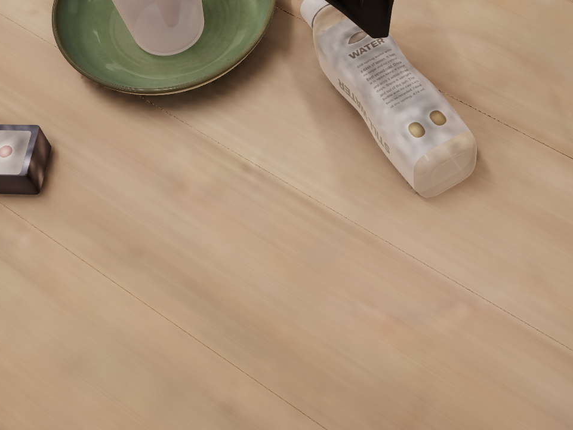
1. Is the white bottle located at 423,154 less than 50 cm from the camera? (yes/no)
No
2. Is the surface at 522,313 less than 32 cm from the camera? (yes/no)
No
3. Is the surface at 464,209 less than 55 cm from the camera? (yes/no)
No
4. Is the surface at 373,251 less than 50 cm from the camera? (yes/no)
No
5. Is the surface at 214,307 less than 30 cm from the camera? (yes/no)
No
